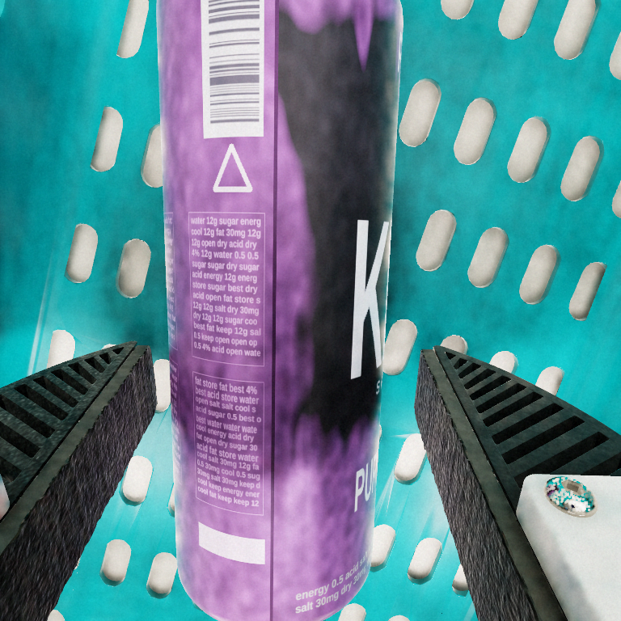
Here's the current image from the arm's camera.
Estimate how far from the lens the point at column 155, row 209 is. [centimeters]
Roughly 13.7 cm from the viewpoint.
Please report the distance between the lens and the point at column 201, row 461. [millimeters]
Around 96 mm.
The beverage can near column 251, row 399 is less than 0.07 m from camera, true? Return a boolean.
False
